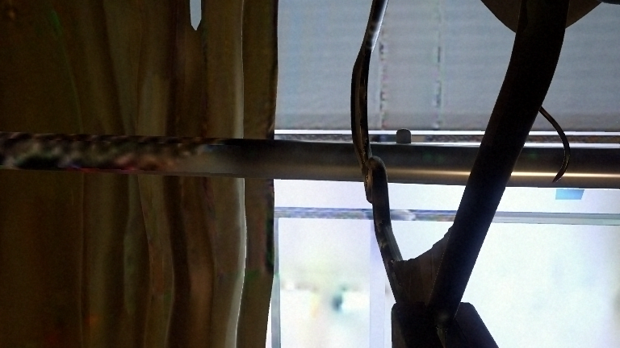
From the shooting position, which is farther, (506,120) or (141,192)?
(141,192)

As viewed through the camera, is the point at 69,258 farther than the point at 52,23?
Yes

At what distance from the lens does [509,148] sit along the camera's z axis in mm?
108

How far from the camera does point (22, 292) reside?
51.73 inches

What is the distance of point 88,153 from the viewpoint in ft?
1.377

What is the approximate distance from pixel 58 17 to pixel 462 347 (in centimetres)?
109.8

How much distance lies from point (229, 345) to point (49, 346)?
378 millimetres

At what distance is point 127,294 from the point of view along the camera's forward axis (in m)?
1.270

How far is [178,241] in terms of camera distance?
4.194 feet

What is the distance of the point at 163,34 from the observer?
1.137 metres

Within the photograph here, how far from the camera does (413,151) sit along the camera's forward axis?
15.48 inches

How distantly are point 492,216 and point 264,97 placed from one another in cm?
111.9

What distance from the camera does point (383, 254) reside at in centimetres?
22.8

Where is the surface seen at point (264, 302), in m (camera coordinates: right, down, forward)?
(-0.076, 0.213, 1.223)

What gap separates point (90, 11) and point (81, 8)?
0.016m

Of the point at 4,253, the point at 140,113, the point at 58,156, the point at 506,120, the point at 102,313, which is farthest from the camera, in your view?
the point at 4,253

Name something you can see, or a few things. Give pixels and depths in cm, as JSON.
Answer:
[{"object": "metal clothes rack", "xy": [310, 164], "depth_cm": 40.0}, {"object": "dark clothes hanger", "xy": [424, 281], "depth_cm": 16.8}]

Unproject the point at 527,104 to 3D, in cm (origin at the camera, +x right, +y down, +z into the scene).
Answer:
(3.0, -0.9, 10.0)
